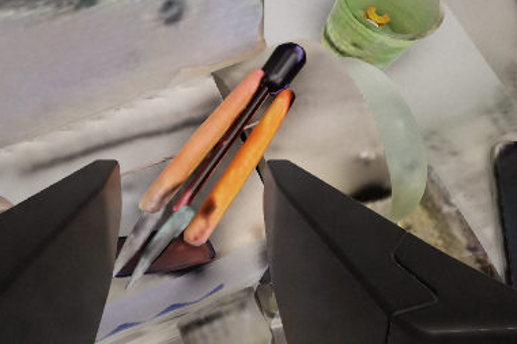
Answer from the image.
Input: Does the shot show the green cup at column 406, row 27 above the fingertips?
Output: Yes.
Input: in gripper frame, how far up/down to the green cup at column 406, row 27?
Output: Down: 4.7 cm.
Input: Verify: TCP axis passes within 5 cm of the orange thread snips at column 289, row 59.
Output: Yes.
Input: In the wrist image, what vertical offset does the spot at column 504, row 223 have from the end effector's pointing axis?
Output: Down: 17.4 cm.
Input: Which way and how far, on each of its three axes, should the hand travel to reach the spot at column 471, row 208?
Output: Right: 21.2 cm / down: 17.0 cm / forward: 27.1 cm.
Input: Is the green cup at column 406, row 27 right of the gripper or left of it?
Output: Right.
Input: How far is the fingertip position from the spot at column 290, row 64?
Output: 10.9 cm.
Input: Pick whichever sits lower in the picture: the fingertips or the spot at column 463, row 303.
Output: The spot at column 463, row 303.
